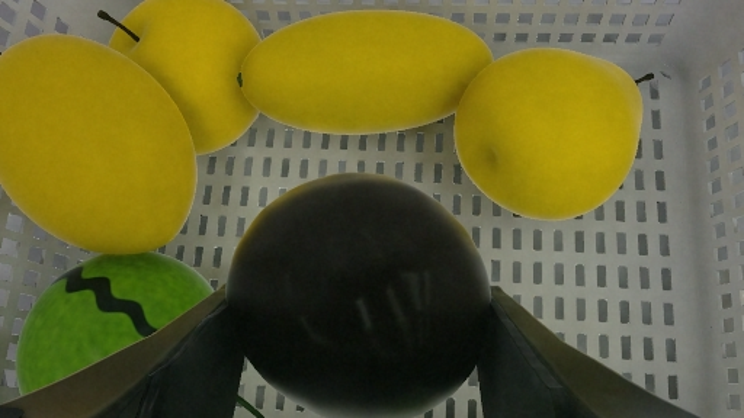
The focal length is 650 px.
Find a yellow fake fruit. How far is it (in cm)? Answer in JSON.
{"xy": [554, 113], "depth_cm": 24.6}
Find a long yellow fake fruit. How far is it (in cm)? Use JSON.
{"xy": [427, 82], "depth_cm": 27.4}
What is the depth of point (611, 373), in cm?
9.6
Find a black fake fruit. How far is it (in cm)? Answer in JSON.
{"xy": [366, 280], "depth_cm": 11.6}
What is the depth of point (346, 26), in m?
0.263
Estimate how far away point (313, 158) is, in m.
0.326
